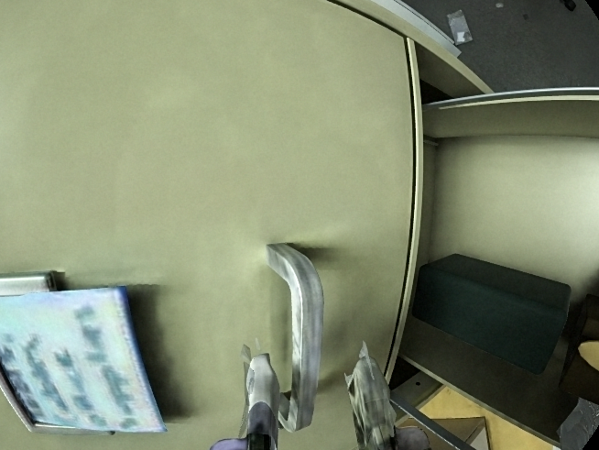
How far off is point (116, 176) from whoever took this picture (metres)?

The camera is 0.072 m from point (116, 176).

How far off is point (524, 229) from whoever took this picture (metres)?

The camera is 0.293 m from point (524, 229).

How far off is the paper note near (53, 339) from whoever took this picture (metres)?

The camera is 0.060 m from the paper note near (53, 339).

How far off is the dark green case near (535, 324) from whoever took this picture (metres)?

The camera is 0.193 m from the dark green case near (535, 324).

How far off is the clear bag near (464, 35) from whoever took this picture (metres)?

The camera is 1.043 m from the clear bag near (464, 35).

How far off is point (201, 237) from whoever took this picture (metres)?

The camera is 0.091 m from point (201, 237).

